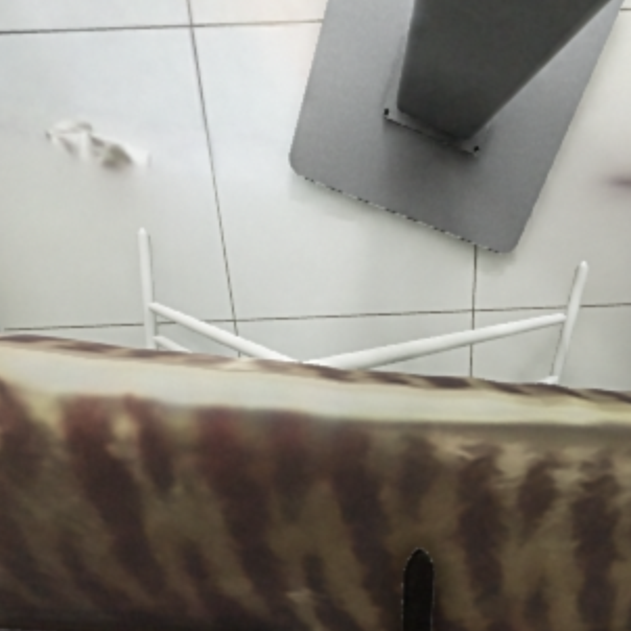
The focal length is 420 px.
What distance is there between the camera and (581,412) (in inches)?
4.10

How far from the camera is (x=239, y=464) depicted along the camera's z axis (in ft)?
0.375

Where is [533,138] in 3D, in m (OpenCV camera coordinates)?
(0.432, -0.307, 0.818)

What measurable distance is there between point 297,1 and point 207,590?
97.6cm

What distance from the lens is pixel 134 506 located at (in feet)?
0.395

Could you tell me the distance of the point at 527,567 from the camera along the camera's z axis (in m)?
0.108

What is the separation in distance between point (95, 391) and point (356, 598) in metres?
0.097

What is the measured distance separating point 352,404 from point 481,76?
0.577 metres

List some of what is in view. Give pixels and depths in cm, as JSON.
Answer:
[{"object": "black strap", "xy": [414, 579], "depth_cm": 10.9}]

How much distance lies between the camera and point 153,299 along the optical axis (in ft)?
3.263

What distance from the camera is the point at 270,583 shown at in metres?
0.121

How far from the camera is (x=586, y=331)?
2.853 feet

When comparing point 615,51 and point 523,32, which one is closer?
point 523,32

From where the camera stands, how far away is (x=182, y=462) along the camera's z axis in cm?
11.6

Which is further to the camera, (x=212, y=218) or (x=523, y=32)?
(x=212, y=218)

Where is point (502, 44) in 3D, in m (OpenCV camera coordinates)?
(0.205, -0.262, 0.471)

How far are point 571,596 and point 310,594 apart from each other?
0.084m
